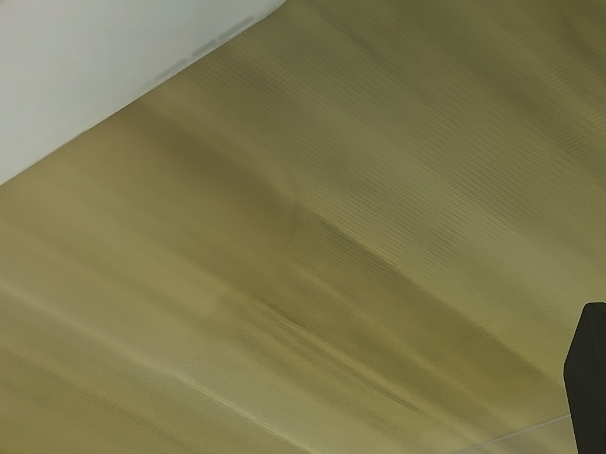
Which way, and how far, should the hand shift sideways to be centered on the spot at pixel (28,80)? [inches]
left: 2.2 in
